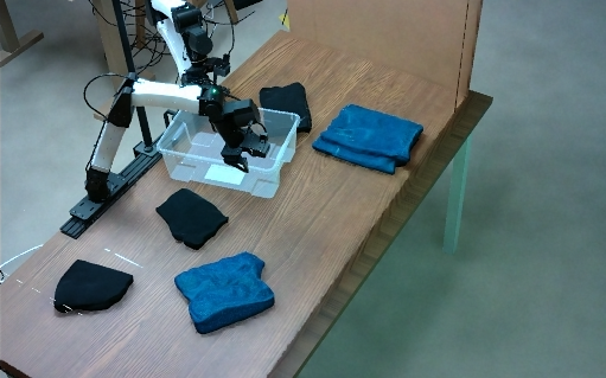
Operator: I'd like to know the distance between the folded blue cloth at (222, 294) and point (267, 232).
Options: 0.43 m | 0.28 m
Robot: 0.28 m
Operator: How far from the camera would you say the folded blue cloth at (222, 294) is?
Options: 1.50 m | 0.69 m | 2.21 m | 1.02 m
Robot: 2.21 m
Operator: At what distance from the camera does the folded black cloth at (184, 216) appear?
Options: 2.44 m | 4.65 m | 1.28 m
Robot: 2.44 m
